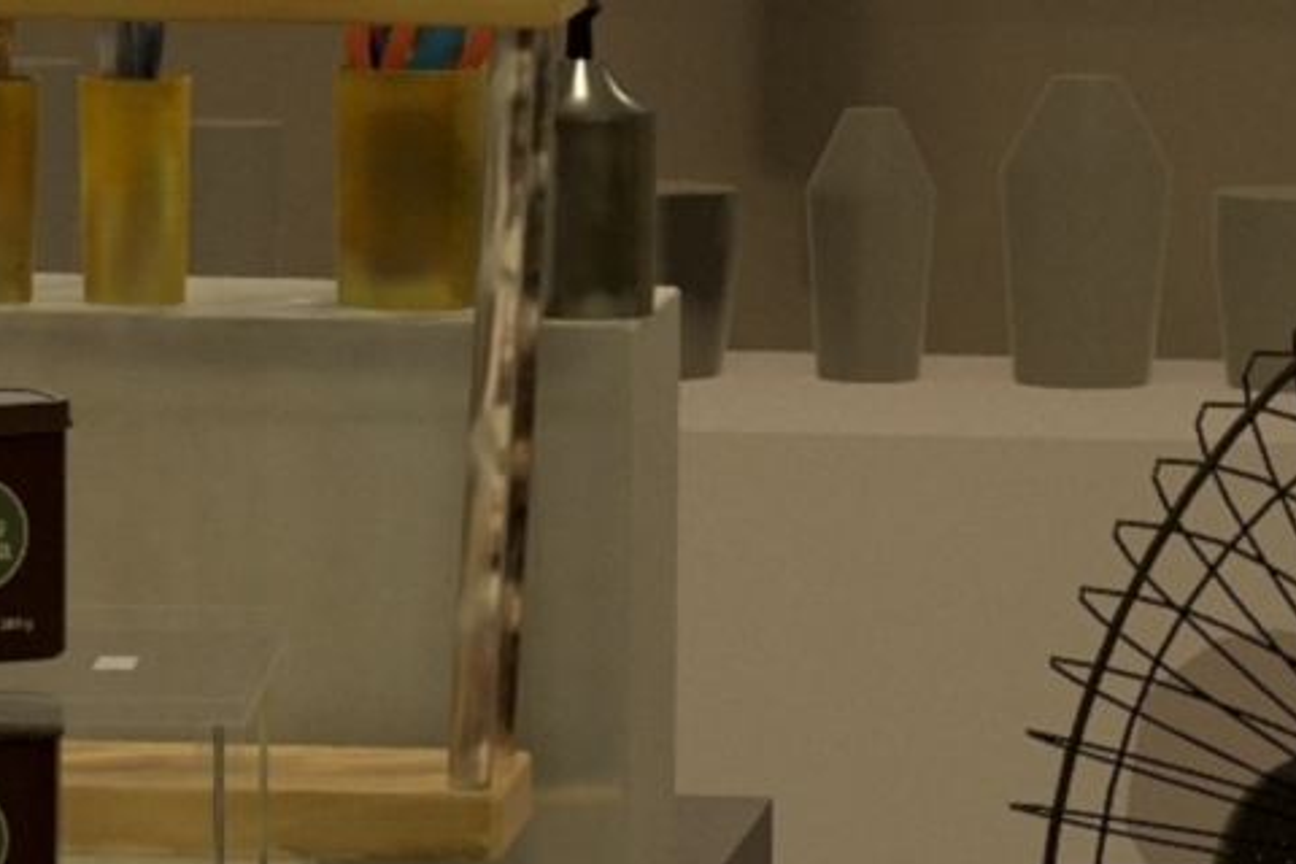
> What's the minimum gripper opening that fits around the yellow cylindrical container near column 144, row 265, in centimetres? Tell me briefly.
Looks like 5 cm.
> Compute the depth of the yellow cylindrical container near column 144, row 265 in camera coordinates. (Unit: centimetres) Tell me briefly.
Approximately 451 cm.
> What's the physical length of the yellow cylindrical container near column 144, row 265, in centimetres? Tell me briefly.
Around 11 cm, longest side.
